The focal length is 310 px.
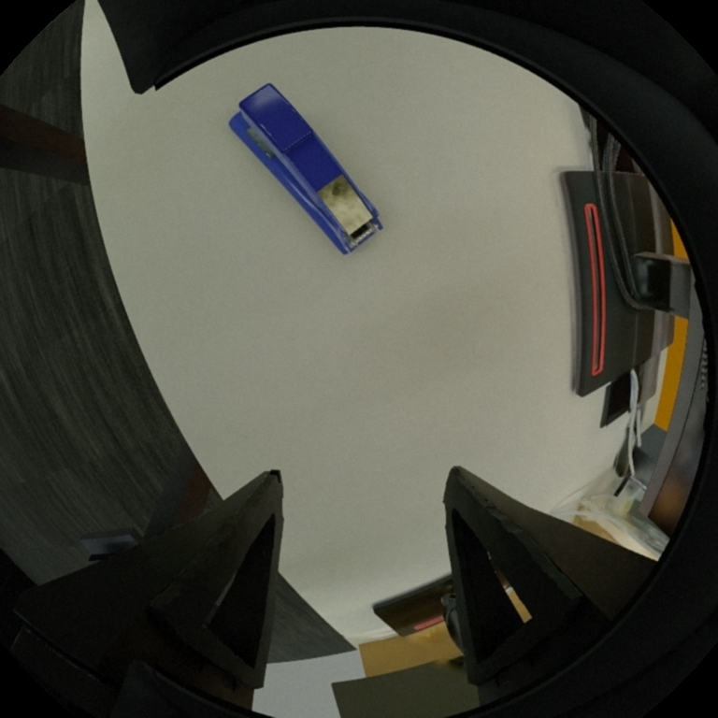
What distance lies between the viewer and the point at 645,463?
31.6cm

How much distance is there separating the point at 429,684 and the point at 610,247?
61.4 centimetres

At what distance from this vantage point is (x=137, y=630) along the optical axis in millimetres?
23

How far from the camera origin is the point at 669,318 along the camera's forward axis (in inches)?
10.86

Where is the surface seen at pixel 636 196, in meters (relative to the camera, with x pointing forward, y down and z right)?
(0.210, -0.172, 0.295)

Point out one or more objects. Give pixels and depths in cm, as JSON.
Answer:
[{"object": "blue stapler", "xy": [293, 137], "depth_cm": 13.2}, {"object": "dark grey cables", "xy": [613, 156], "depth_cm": 19.9}]

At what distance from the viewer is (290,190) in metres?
0.177

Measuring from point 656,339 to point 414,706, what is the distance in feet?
2.043

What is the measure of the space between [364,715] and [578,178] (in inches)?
28.85

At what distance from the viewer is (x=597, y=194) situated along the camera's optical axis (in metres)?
0.200

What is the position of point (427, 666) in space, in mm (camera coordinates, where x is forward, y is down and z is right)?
(315, 478, 107)

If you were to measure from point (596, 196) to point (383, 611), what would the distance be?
1.866ft

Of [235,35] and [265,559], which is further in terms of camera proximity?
[265,559]

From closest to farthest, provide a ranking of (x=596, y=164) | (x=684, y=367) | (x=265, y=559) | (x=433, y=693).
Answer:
1. (x=265, y=559)
2. (x=684, y=367)
3. (x=596, y=164)
4. (x=433, y=693)

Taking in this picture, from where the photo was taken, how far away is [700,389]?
150 mm

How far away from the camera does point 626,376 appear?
0.304m

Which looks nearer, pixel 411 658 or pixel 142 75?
pixel 142 75

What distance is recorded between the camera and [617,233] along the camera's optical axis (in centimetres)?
21.6
